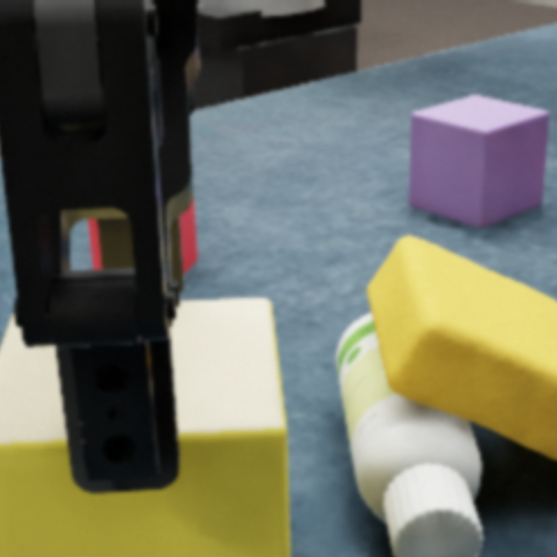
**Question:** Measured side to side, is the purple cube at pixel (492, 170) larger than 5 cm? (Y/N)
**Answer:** Y

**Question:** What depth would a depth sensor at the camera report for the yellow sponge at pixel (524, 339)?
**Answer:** The depth is 33.0 cm.

